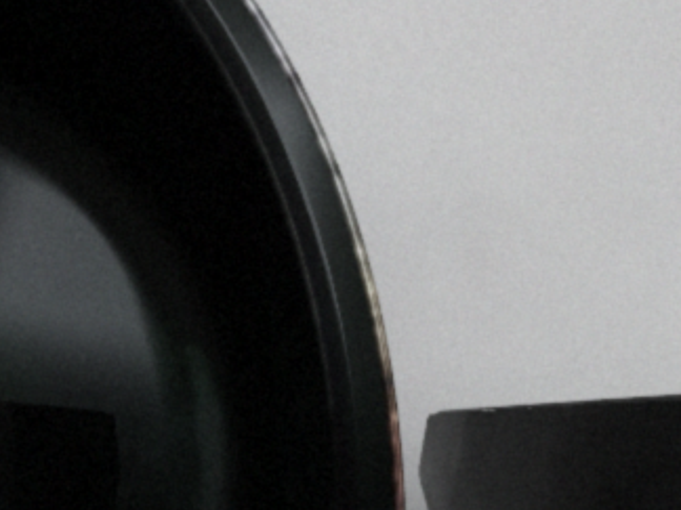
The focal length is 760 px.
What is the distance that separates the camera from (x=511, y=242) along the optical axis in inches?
6.36

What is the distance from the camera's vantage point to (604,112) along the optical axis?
6.71 inches

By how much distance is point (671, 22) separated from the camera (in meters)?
0.177

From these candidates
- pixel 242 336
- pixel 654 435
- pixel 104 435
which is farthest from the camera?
pixel 242 336

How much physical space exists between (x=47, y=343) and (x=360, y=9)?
0.317 feet

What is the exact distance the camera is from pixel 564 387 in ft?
0.514

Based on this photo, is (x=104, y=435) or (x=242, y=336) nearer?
(x=104, y=435)

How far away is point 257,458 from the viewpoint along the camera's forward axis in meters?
0.134

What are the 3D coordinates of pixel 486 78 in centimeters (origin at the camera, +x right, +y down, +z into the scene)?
(3.0, -3.7, 16.8)

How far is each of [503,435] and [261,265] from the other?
0.165 ft

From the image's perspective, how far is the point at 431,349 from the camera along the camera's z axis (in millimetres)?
155

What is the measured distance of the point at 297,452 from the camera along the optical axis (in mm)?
114

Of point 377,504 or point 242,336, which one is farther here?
point 242,336

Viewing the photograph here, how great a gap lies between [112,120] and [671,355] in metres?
0.120

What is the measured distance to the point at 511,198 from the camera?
16.4cm

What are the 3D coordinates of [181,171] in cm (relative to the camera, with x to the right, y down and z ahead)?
(-2.9, -1.5, 13.5)

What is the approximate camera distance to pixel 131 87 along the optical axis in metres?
0.127

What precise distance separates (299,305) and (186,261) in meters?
0.054

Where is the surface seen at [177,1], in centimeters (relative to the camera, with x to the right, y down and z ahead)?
(-1.8, -2.8, 8.4)

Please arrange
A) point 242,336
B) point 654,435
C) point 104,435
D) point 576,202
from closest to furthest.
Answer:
point 654,435
point 104,435
point 242,336
point 576,202

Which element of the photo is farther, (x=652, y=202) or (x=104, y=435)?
(x=652, y=202)

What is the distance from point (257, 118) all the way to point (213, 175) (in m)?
0.044

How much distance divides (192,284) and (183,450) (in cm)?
3.2
